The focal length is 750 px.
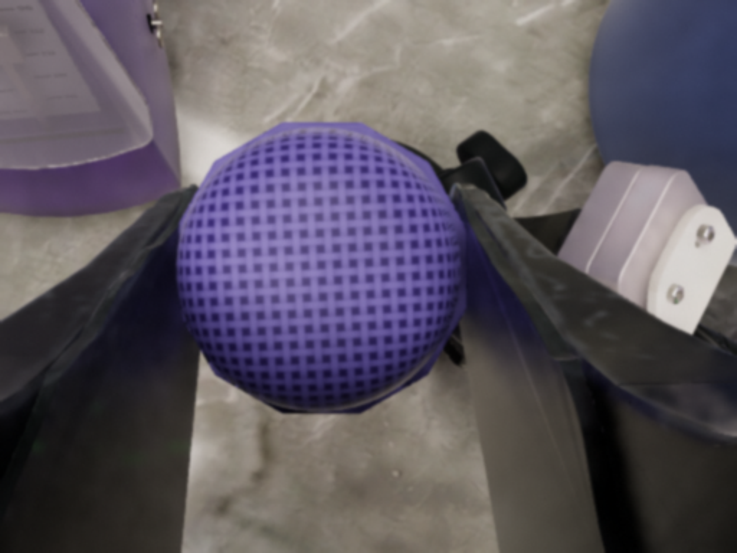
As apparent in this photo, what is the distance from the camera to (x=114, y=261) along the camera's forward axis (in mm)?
106

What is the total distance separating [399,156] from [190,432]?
61 mm

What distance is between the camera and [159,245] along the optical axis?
0.113 meters

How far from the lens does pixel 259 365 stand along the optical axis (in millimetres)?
103

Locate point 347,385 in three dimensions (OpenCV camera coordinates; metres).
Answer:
(-0.003, 0.015, 0.104)

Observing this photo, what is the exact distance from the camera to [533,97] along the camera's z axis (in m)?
0.414

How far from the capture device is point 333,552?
0.389 m

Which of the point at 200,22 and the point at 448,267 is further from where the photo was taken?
the point at 200,22

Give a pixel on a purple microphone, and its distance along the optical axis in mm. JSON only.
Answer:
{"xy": [331, 298], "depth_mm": 101}

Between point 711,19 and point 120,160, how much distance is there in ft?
0.786

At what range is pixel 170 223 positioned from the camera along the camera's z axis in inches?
4.92

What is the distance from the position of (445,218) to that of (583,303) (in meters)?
0.027

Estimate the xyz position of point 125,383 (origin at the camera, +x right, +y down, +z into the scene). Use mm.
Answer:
(-32, 14, 98)

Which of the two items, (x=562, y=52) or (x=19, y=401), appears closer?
(x=19, y=401)

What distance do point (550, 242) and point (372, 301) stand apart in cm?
18.8

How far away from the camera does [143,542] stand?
10.4 centimetres

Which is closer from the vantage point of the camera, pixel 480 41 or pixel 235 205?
pixel 235 205

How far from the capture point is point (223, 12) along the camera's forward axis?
0.386 meters
